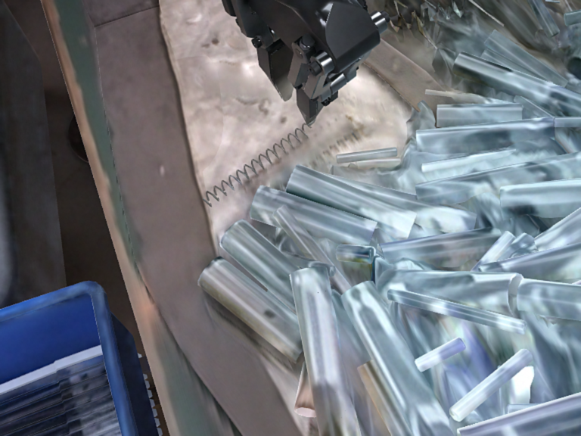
Seen from the camera, of the grey tube at (284, 322) and the spot at pixel (39, 426) the further one is the spot at pixel (39, 426).
The distance from the camera to the spot at pixel (136, 401) is 0.672 metres.
Given the spot at pixel (202, 10) and the spot at pixel (20, 342), the farther one from the lens is the spot at pixel (20, 342).
